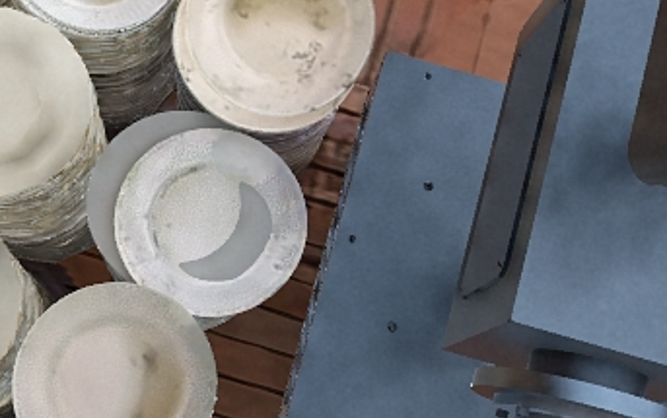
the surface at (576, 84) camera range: 0.86 metres
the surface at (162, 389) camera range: 1.35 metres
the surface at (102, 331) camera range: 1.35 metres
